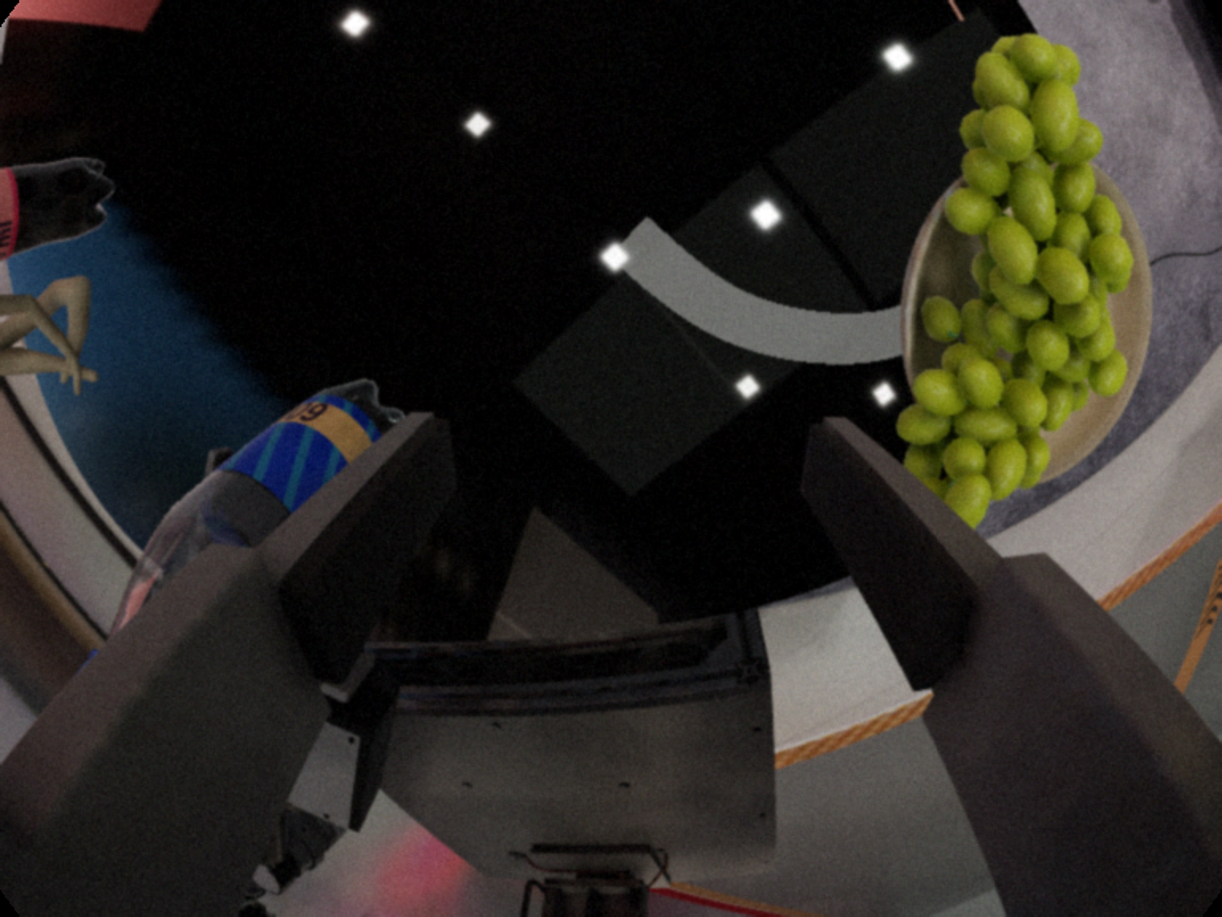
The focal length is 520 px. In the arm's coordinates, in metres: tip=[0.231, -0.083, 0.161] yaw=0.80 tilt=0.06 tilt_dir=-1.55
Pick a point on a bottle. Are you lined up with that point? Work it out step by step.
Bottle: at (88, 198)
Where the gripper would land: (642, 287)
Gap right in the image ~ -0.380 m
Gap up in the image ~ 0.113 m
Image right, in the arm's axes = (cos(yaw), sin(yaw)) = (cos(0.80), sin(0.80)) = (0.697, 0.717)
Image up, in the arm's axes = (-sin(yaw), cos(yaw)) = (-0.717, 0.697)
Move = gap right * image right + gap up * image up = -0.380 * (0.697, 0.717) + 0.113 * (-0.717, 0.697) = (-0.346, -0.194) m
Target = tip + move = (0.231, -0.083) + (-0.346, -0.194) = (-0.115, -0.277) m
Length of the move = sqrt((-0.346)**2 + (-0.194)**2) = 0.397 m
Lined up (within 0.02 m)? 0.397 >= 0.02, so no
